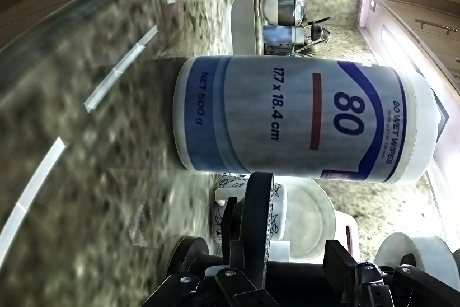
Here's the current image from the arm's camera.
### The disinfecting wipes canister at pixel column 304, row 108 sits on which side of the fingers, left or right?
right

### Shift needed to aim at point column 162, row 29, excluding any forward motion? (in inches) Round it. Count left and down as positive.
+3, -6

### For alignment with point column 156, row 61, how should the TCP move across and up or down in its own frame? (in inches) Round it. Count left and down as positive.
+3, -5

